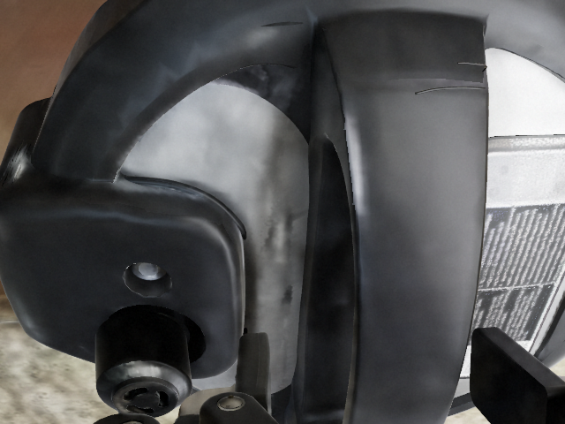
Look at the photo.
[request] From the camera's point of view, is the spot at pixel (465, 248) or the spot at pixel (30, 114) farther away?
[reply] the spot at pixel (30, 114)
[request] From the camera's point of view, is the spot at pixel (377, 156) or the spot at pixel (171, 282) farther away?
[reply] the spot at pixel (171, 282)
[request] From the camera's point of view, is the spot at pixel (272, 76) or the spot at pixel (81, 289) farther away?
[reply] the spot at pixel (81, 289)
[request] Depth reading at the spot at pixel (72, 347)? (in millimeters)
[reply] 205 millimeters
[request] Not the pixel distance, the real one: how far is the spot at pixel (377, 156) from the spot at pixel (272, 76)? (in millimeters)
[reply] 39 millimeters
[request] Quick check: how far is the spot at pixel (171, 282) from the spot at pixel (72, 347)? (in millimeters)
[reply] 54 millimeters
